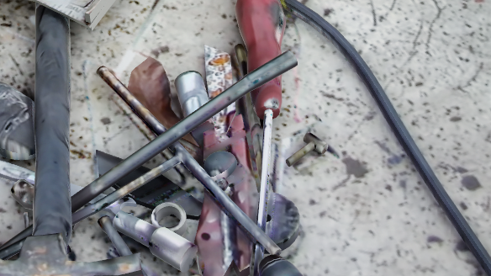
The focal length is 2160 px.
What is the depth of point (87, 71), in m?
1.45
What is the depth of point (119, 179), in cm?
135.8
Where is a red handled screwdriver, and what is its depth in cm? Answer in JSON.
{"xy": [263, 31], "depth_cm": 143.2}
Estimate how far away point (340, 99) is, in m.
1.42
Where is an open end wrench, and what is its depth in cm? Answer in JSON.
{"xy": [25, 173], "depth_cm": 138.8}
